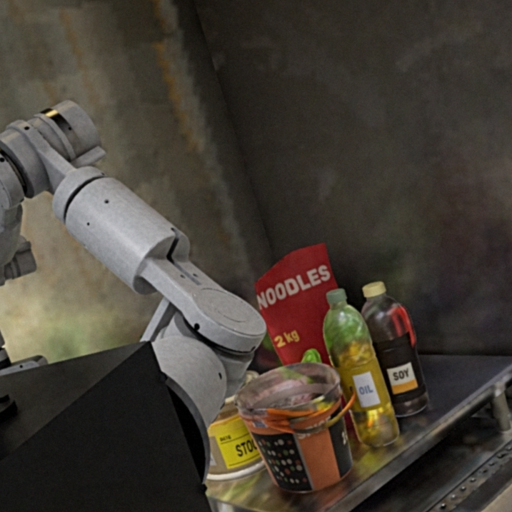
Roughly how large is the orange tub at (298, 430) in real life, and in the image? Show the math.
True span ≈ 17.7 cm
Edges: (258, 450), (355, 399)
Span in the image = √((355 − 258)² + (450 − 399)²) = 110 px
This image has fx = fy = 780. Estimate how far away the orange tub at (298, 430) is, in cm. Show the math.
Depth = focal length × true span ÷ span in the image = 780 × 17.7 ÷ 110 = 125.5 cm
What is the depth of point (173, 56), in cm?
182.0
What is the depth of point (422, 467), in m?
1.505
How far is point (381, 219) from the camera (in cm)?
170.9
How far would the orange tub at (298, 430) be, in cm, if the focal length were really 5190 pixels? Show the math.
Depth = focal length × true span ÷ span in the image = 5190 × 17.7 ÷ 110 = 835.1 cm
